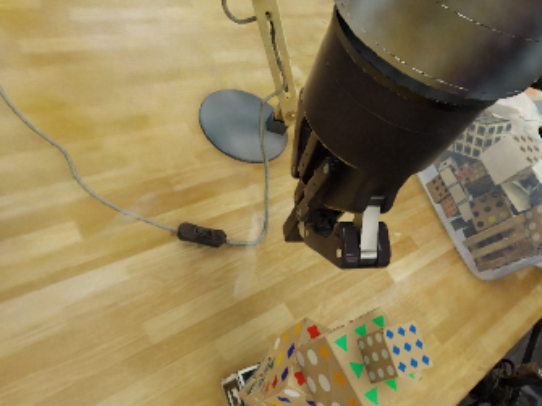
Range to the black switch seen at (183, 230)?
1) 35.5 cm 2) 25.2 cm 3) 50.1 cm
3)
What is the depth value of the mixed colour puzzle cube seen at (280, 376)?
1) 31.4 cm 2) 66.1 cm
1)
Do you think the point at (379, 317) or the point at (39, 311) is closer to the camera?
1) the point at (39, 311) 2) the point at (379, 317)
2)
